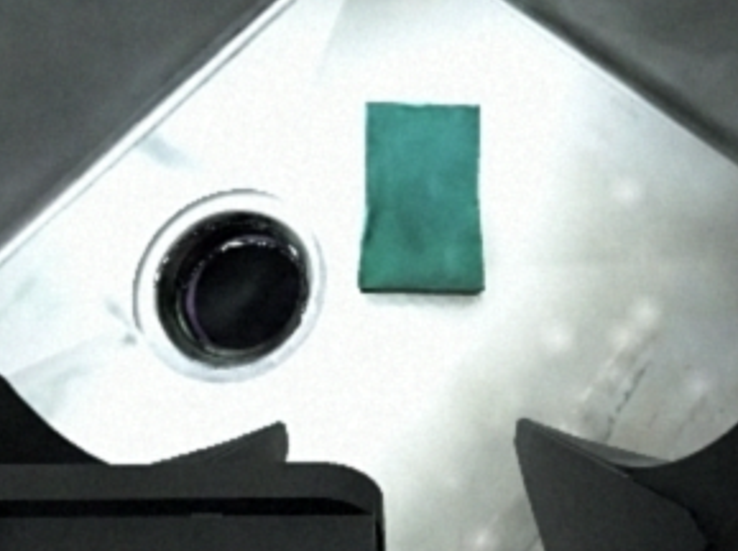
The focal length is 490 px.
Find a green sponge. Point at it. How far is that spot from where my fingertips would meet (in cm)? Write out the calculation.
Where the fingertips would meet: pixel (401, 434), depth ≈ 15.5 cm
Green sponge: pixel (425, 230), depth ≈ 26.6 cm
Forward = object depth - fingertip depth = 26.6 - 15.5 = 11.1 cm
Right of the fingertips ≈ 1.4 cm
Down from the fingertips ≈ -6.6 cm
Straight-line distance = √(forward² + right² + down²) = √(11.1² + 1.4² + (-6.6)²) = 13.0 cm
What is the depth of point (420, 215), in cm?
26.8
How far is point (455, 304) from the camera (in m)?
0.281
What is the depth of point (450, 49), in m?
0.319
